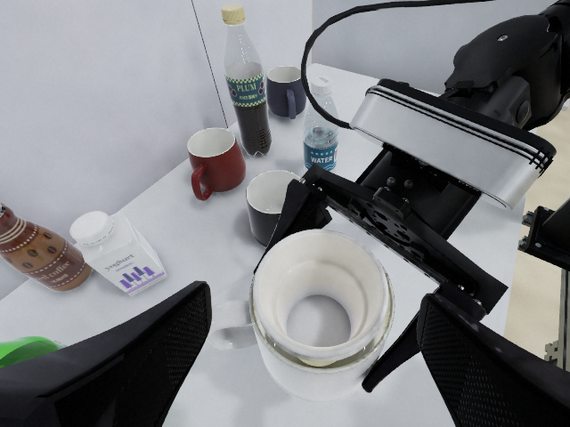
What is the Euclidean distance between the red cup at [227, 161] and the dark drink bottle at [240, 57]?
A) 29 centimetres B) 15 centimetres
B
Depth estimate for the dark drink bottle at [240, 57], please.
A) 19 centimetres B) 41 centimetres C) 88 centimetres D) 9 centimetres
B
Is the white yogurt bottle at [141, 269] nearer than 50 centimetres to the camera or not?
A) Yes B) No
A
